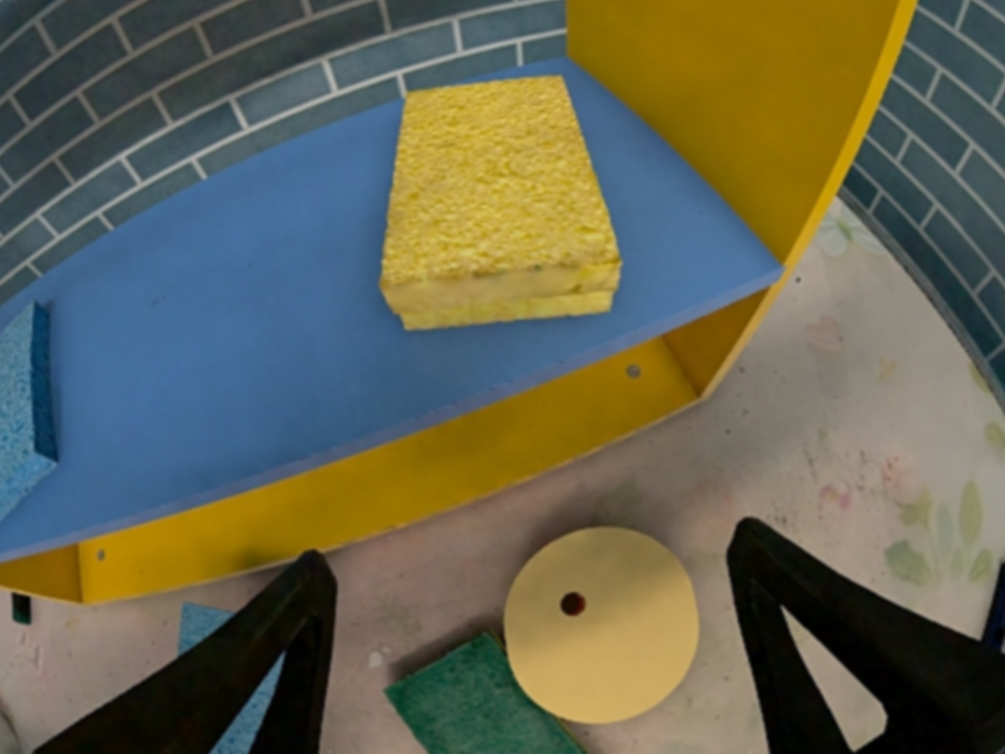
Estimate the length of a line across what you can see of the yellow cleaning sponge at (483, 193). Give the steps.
True span ≈ 7.5 cm
Opposite edges: (389, 203), (597, 181)
Span in pixels = √((597 - 389)² + (203 - 181)²) = 209 px
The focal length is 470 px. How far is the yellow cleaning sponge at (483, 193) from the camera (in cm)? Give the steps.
Distance = focal length × true span / span in pixels = 470 × 7.5 / 209 = 16.9 cm
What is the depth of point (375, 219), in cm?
20.5
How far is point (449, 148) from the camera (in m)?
0.179
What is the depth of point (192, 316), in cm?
18.8
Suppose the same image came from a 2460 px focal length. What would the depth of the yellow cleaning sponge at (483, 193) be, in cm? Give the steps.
Distance = focal length × true span / span in pixels = 2460 × 7.5 / 209 = 88.3 cm
